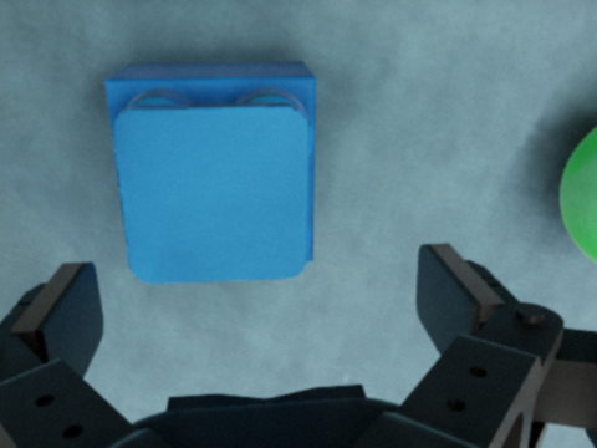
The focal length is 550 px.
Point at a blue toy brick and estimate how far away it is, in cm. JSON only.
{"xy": [187, 205], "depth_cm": 15.8}
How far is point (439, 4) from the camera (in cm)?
19.8
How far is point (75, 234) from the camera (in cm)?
22.2
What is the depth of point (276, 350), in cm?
25.1
